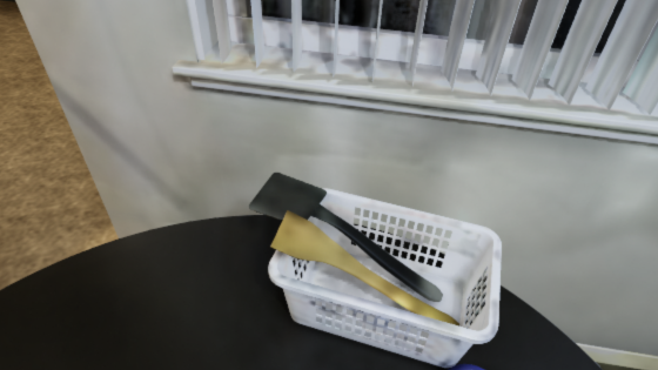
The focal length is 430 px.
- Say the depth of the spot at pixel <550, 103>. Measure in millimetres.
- 859 mm
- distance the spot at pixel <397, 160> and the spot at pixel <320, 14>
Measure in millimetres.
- 369 mm
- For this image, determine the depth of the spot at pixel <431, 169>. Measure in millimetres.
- 1013 mm
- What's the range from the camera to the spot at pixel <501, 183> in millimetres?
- 1003 mm
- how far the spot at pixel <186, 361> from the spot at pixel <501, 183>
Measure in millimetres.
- 767 mm
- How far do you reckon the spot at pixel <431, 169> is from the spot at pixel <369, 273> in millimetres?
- 477 mm
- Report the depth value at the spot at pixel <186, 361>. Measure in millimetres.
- 579 mm
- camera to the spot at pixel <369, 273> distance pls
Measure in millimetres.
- 604 mm
